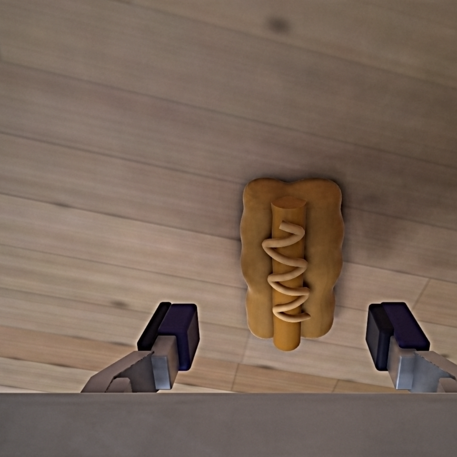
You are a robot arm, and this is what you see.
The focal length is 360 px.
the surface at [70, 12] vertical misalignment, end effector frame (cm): 13.0 up
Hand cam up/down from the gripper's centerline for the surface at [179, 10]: up
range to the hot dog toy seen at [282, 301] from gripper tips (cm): 1.6
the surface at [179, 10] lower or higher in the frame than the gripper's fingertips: higher
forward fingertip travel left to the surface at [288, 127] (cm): 2.6
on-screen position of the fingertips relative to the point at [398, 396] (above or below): above
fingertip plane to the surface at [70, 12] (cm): 1.7
